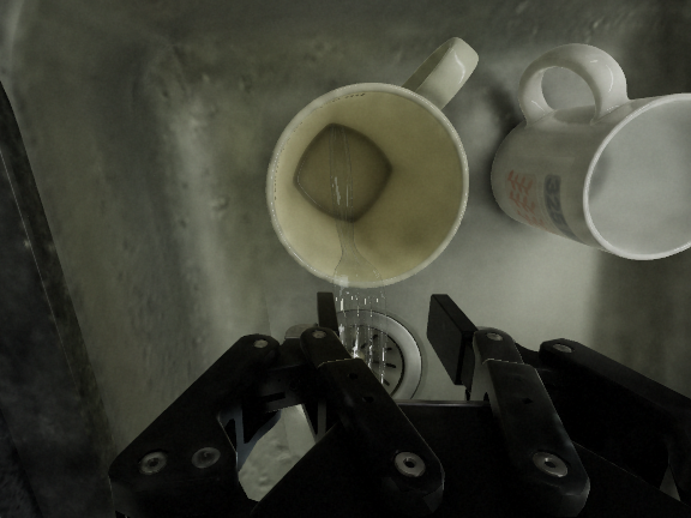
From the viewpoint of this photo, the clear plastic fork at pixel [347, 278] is 174 millimetres away.
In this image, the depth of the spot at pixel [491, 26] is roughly 248 millimetres.
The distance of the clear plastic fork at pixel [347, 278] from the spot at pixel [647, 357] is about 314 millimetres.
